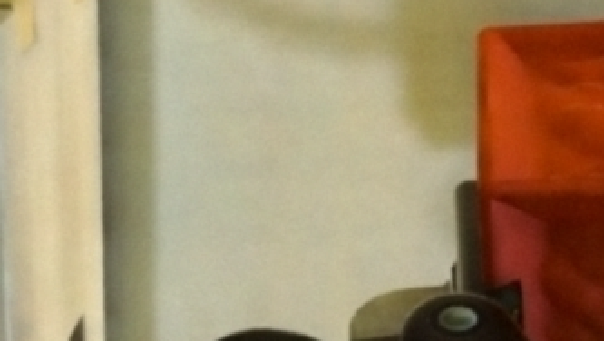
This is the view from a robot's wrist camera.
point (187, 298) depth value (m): 0.238
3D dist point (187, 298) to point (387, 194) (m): 0.044
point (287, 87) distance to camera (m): 0.220
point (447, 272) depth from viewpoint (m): 0.232
